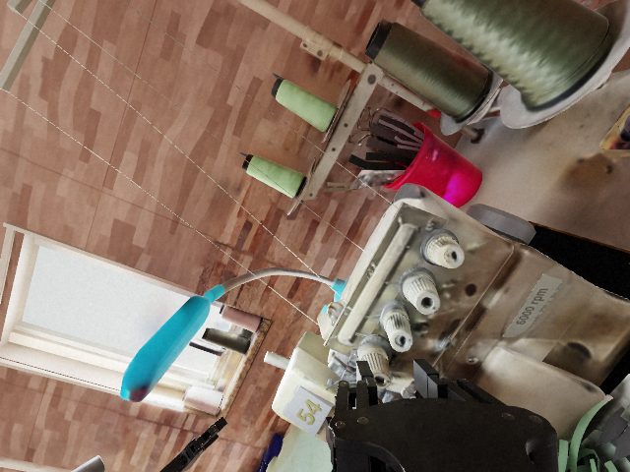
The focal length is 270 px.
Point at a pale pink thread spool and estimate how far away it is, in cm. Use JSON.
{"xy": [195, 393], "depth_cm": 75.1}
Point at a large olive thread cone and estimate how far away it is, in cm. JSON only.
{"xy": [416, 51], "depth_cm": 35.1}
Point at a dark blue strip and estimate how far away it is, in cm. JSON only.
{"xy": [267, 458], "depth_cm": 76.8}
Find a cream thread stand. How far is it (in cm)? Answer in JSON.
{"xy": [496, 104], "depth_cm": 35.0}
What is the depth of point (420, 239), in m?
0.211
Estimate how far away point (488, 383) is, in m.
0.218
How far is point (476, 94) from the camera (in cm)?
36.9
